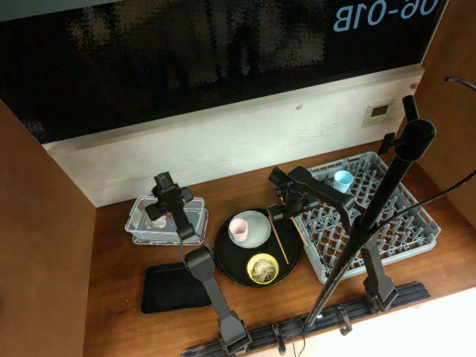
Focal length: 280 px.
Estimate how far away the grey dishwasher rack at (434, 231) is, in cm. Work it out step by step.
True span ≈ 23.3 cm
Opposite edges: (379, 244), (436, 224)
Apparent span = sqrt((436 - 379)^2 + (244 - 224)^2) = 60 px
Depth = focal length * true span / apparent span = 280 * 23.3 / 60 = 108.7 cm
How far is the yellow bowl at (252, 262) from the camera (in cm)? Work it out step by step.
True span ≈ 11.7 cm
Opposite edges: (252, 257), (273, 279)
Apparent span = sqrt((273 - 252)^2 + (279 - 257)^2) = 30 px
Depth = focal length * true span / apparent span = 280 * 11.7 / 30 = 109.2 cm
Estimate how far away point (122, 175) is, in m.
1.256
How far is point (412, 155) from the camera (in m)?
0.264
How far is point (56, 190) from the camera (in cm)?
106.7
